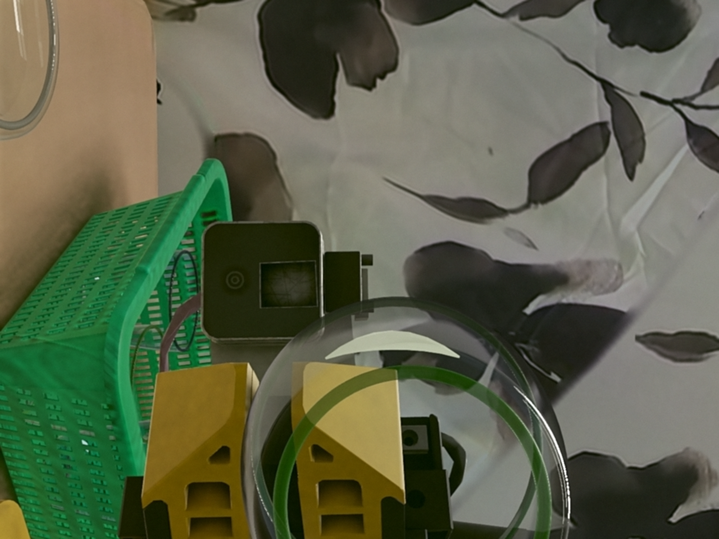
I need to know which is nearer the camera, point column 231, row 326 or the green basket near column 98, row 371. Point column 231, row 326.
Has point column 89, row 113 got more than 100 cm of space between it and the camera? No.
